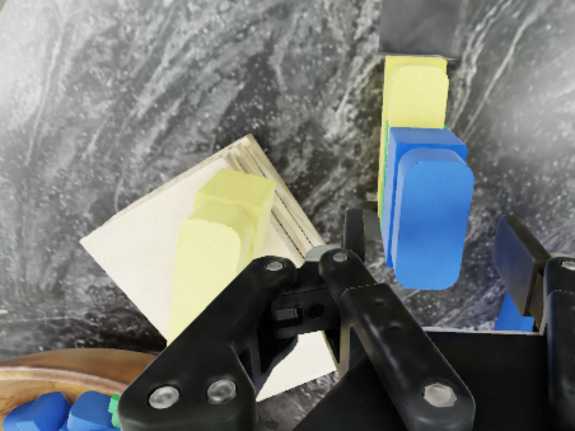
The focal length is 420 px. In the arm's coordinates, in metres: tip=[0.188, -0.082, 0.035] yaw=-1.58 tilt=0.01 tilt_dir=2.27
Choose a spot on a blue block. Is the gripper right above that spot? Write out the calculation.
Blue block: at (417, 230)
Going straight down, the gripper lands at: (425, 223)
Gap right in the picture ≈ -0.003 m
Gap up in the picture ≈ -0.003 m
Picture right, in the arm's axes = (cos(yaw), sin(yaw)) = (cos(-1.58), sin(-1.58)) = (-0.009, -1.000)
Picture up, in the arm's axes = (-sin(yaw), cos(yaw)) = (1.000, -0.009)
Move = gap right · picture right + gap up · picture up = -0.003 · (-0.009, -1.000) + (-0.003) · (1.000, -0.009) = (-0.003, 0.003) m
Target = tip + move = (0.188, -0.082) + (-0.003, 0.003) = (0.185, -0.079) m
Distance to move = √((-0.003)² + 0.003²) = 0.004 m
Lined up (within 0.02 m)? 0.004 < 0.02, so yes
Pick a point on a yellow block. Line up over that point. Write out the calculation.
Yellow block: at (411, 99)
Going straight down, the gripper lands at: (425, 223)
Gap right in the picture ≈ -0.004 m
Gap up in the picture ≈ 0.043 m
Picture right, in the arm's axes = (cos(yaw), sin(yaw)) = (cos(-1.58), sin(-1.58)) = (-0.009, -1.000)
Picture up, in the arm's axes = (-sin(yaw), cos(yaw)) = (1.000, -0.009)
Move = gap right · picture right + gap up · picture up = -0.004 · (-0.009, -1.000) + 0.043 · (1.000, -0.009) = (0.043, 0.004) m
Target = tip + move = (0.188, -0.082) + (0.043, 0.004) = (0.231, -0.078) m
Distance to move = √(0.043² + 0.004²) = 0.043 m
Lined up before moving (within 0.02 m)? 0.043 ≥ 0.02, so no
